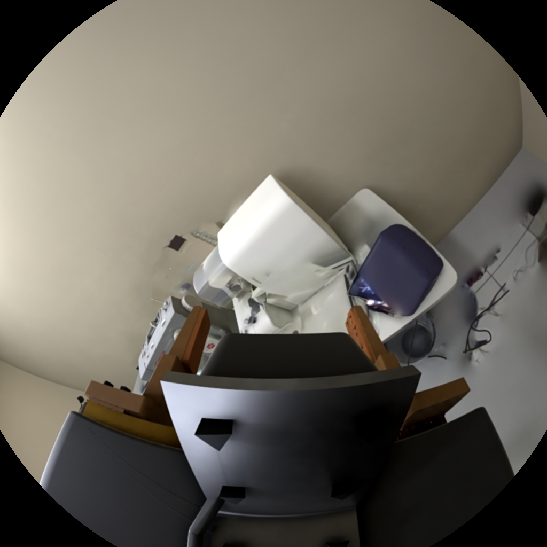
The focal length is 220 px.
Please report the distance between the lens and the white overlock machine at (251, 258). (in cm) 47.6
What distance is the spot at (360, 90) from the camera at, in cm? 40.1
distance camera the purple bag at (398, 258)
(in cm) 41.2
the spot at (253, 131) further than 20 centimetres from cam yes
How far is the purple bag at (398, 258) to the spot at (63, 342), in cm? 156.9
